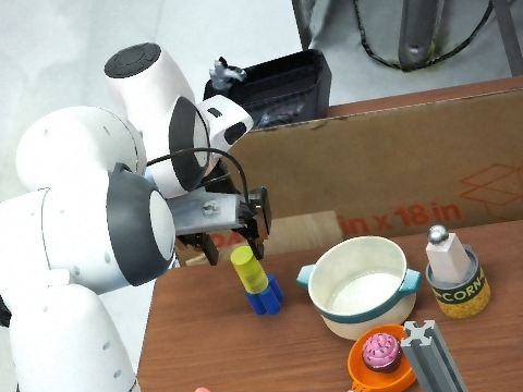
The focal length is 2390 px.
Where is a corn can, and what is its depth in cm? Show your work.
Position in the image: (452, 301)
Opposite edges: (439, 305), (487, 284)
Span in pixels = √((487 - 439)² + (305 - 284)²) = 52 px
True span ≈ 6.3 cm
Depth = focal length × true span / span in pixels = 2390 × 6.3 / 52 = 289.6 cm
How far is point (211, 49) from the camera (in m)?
4.57
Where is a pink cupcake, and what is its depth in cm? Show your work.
Position in the image: (386, 358)
Opposite edges: (379, 372), (385, 333)
Span in pixels = √((385 - 379)² + (372 - 333)²) = 39 px
True span ≈ 4.7 cm
Depth = focal length × true span / span in pixels = 2390 × 4.7 / 39 = 288.0 cm
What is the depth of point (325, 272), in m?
2.95
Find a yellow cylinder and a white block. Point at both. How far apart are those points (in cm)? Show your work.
Yellow cylinder: at (252, 278), depth ≈ 294.7 cm
White block: at (448, 257), depth ≈ 281.1 cm
Offset in the image plane ≈ 22.7 cm
Depth offset = 294.7 - 281.1 = 13.6 cm
Total distance = √(offset in the image plane² + depth offset²) = √(22.7² + 13.6²) = 26.5 cm
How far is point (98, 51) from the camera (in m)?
4.69
